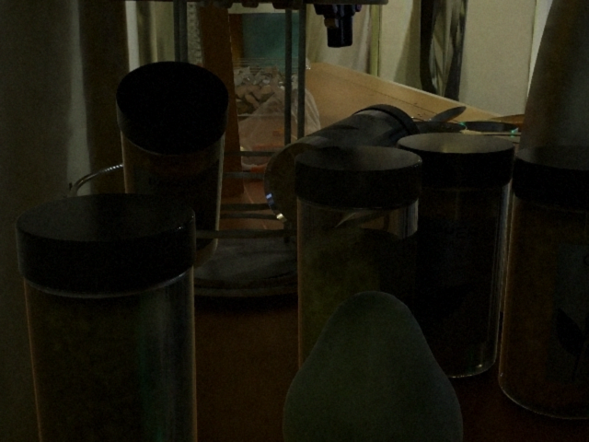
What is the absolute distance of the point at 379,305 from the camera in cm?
18.9

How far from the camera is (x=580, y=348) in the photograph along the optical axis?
0.240 metres

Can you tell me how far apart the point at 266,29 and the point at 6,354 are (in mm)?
982

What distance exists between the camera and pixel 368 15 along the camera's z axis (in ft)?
8.119

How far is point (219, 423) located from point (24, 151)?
0.121m

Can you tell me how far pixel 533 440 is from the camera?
0.240 metres

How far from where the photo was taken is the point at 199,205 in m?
0.303

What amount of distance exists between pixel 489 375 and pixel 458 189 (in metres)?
0.080

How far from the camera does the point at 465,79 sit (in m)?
2.680

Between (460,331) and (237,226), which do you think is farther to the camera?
(237,226)

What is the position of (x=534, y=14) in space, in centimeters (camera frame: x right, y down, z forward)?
(90.6, -78.1, 266.7)

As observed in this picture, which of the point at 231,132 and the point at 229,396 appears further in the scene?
the point at 231,132

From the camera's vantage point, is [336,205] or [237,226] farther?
[237,226]

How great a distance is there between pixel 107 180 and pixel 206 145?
40.2 cm

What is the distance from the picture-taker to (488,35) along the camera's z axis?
2.651 m

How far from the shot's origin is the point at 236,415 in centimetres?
25.6

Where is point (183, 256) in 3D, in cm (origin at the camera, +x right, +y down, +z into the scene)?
(-2.7, 0.9, 17.4)
